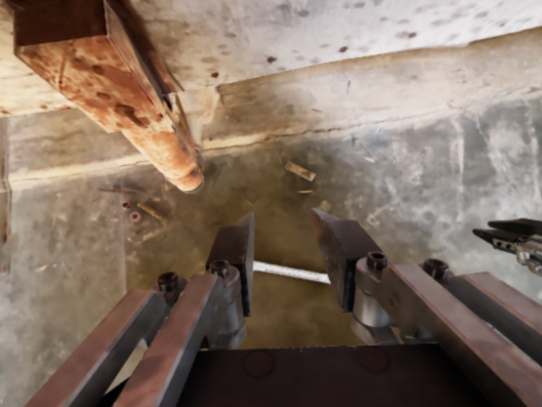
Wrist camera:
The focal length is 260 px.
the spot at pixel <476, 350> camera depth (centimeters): 3.7
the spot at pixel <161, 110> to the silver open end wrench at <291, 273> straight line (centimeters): 31.4
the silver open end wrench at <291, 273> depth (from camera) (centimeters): 43.6
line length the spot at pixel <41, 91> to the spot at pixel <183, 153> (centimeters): 15.4
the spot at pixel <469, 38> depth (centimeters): 30.0
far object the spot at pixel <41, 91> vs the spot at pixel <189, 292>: spot at pixel <41, 91>
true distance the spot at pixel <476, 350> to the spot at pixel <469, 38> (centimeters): 38.3
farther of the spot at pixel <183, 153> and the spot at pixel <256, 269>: spot at pixel <256, 269>
